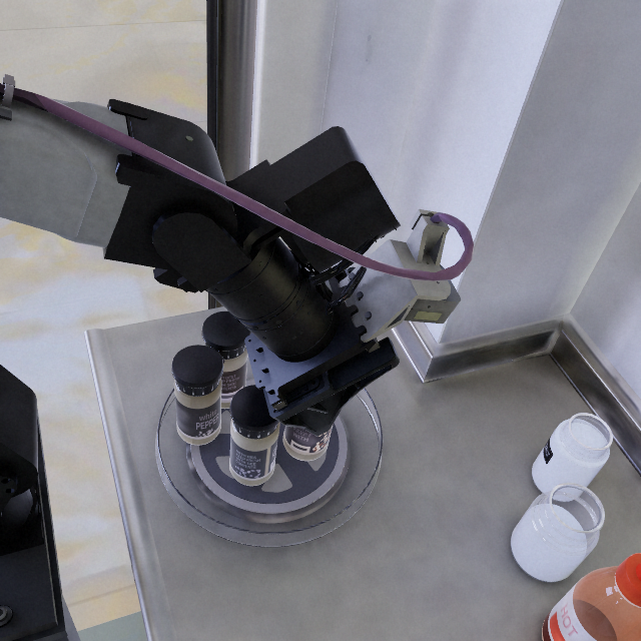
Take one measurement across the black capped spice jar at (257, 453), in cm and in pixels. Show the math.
Real span ≈ 3.8 cm
Edges: (230, 451), (275, 455)
Span in the image = √((275 - 230)² + (455 - 451)²) = 45 px
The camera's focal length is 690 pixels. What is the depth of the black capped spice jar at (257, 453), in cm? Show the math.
Depth = focal length · real span / span in the image = 690 · 3.8 / 45 = 58.3 cm
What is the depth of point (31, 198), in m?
0.333
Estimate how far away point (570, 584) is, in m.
0.603
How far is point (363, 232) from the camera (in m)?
0.410
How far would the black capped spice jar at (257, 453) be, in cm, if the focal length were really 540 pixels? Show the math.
Depth = focal length · real span / span in the image = 540 · 3.8 / 45 = 45.6 cm
